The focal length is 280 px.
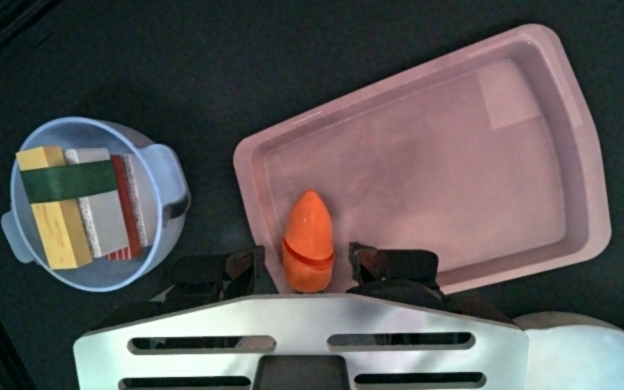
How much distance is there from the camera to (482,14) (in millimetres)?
174

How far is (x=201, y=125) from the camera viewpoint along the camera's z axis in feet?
0.72

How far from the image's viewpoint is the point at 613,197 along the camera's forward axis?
0.17m

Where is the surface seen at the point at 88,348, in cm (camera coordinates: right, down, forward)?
(-7.3, 5.0, 9.1)

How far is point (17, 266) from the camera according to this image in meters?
0.28

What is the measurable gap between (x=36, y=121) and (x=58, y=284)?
0.16 m

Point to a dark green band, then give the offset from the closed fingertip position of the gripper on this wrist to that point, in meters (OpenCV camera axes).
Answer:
(72, 177), offset (-0.139, -0.053, -0.042)

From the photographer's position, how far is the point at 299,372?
8.3 cm

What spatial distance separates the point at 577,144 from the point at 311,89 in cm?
16.8

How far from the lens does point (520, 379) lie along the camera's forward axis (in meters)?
0.09

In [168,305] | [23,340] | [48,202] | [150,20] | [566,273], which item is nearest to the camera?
[168,305]

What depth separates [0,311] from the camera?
0.29m

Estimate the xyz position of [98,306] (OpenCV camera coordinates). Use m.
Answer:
(-0.204, 0.107, 0.265)

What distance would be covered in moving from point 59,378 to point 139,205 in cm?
24.1

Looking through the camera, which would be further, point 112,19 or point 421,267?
point 112,19

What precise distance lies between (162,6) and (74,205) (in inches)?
6.33

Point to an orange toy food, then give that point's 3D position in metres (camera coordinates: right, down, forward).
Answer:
(303, 270), at (-0.006, 0.049, 0.179)

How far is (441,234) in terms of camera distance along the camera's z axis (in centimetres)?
19.5

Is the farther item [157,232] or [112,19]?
[112,19]
